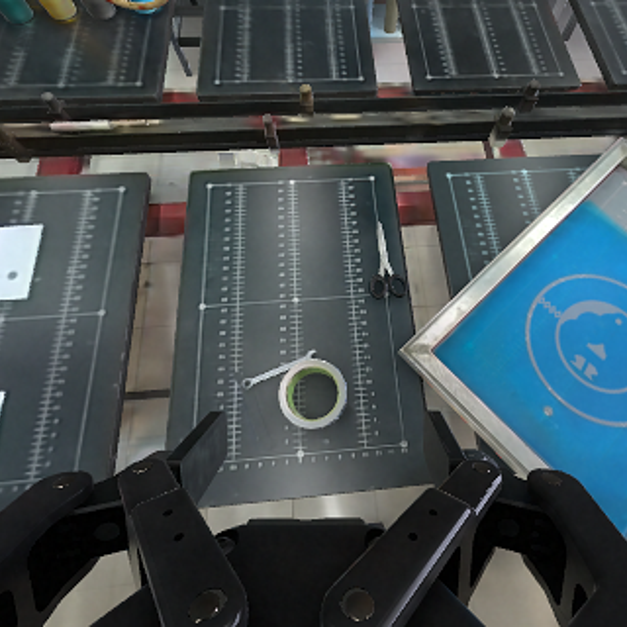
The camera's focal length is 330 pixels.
How far off are the gripper fingertips from the tape roll at 289,412?
(1) 106 centimeters (2) 20 centimeters (3) 60 centimeters (4) 35 centimeters
4

gap between jaw tips and pixel 304,473?
(1) 5 centimeters (2) 10 centimeters (3) 20 centimeters (4) 40 centimeters
4

Would you say pixel 263,473 is left or right of the gripper?
(1) right (2) left
2

Which side of the fingers is pixel 281,492 on, and how far over?
(1) left 10 centimeters (2) right 10 centimeters
1

how much further forward from the gripper tips to pixel 281,492
(1) 16 centimeters (2) 29 centimeters
2

Please tell me if, in the camera image, the end effector must shift up or down to be aimed at pixel 281,492.
(1) down (2) up
1

What forward advance puts the fingertips level with pixel 263,473?
(1) 16 centimeters (2) 30 centimeters (3) 9 centimeters
2

